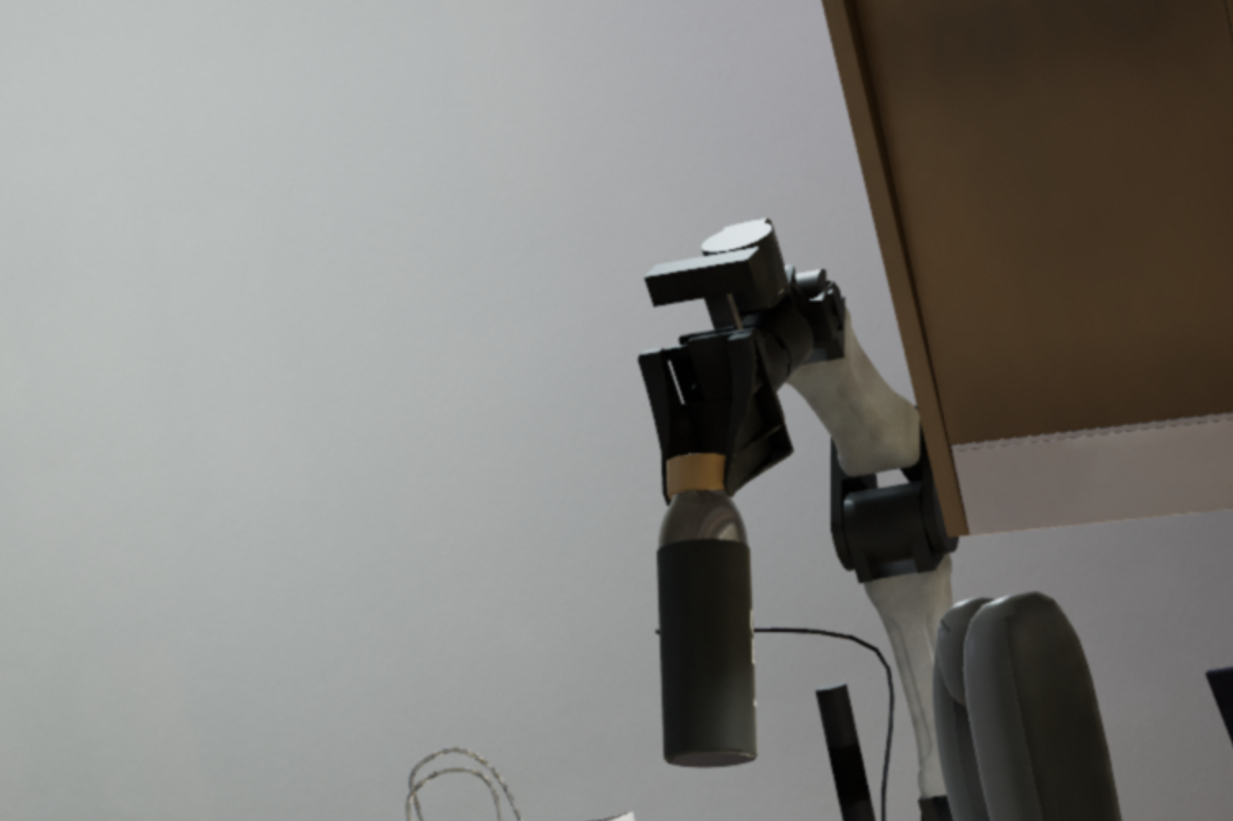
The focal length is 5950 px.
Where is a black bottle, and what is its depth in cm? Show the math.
Location: (723, 677)
Endpoints: (700, 489), (711, 766)
Apparent size = sqrt((711 - 700)**2 + (766 - 489)**2) = 277 px
Real size ~ 20.9 cm
Distance from the camera = focal length * real size / apparent size = 5950 * 20.9 / 277 = 448.9 cm
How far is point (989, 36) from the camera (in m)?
3.73
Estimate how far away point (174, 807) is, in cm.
607.0
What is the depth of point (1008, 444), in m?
3.80
